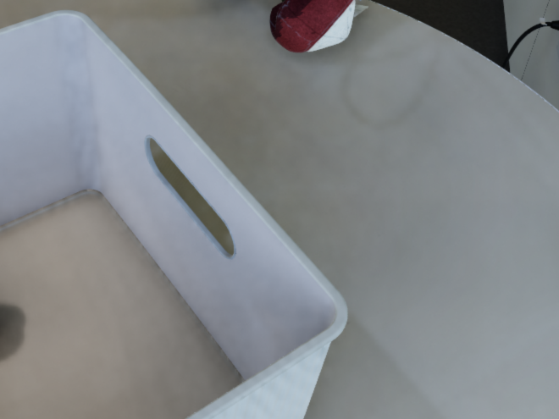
* **measured depth of the surface at x=427, y=86 (inches):** 27.9
* **measured depth of the surface at x=136, y=361 (inches):** 20.0
* **measured depth of the surface at x=262, y=279 (inches):** 16.4
* **measured depth of the surface at x=340, y=266 (inches):** 22.5
* **measured depth of the surface at x=33, y=123 (inches):** 20.9
